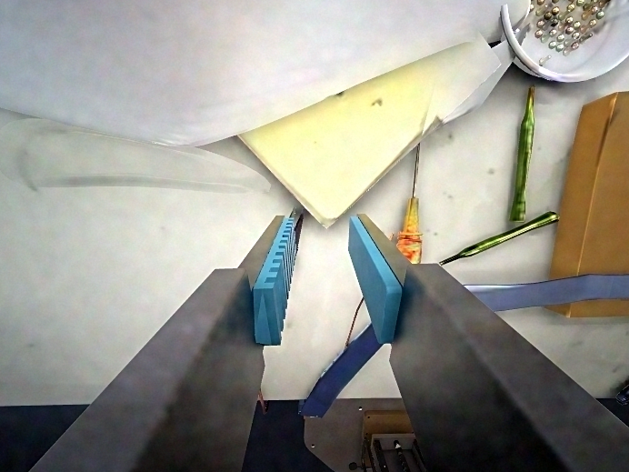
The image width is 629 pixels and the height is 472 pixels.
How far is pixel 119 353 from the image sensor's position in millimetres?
175

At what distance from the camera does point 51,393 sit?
17.7 centimetres

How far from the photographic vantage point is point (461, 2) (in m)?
0.130

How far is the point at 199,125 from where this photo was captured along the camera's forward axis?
134mm

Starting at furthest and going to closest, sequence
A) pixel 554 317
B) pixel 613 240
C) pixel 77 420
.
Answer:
pixel 554 317
pixel 613 240
pixel 77 420

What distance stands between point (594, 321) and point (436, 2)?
0.300 m

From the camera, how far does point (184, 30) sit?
107mm

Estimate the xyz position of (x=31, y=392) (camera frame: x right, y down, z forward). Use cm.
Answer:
(-23.4, 13.1, 17.7)

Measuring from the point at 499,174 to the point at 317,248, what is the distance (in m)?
0.161

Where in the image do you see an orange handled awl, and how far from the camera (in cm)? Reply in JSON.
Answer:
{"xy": [406, 238], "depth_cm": 15.4}

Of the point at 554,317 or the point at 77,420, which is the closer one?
the point at 77,420

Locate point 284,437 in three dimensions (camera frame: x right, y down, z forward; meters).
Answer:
(-0.155, 1.089, 1.063)

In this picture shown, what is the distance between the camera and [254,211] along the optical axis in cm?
16.5

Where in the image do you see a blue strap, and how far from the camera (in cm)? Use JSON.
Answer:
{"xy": [579, 284], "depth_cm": 15.3}

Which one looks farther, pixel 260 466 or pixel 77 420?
pixel 260 466

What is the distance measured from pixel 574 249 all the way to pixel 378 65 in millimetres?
209

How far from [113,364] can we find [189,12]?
248 millimetres

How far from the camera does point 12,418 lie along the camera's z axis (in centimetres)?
101.6

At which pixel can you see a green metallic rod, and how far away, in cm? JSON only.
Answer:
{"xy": [476, 249], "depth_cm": 16.3}

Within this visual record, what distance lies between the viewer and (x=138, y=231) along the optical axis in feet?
0.541
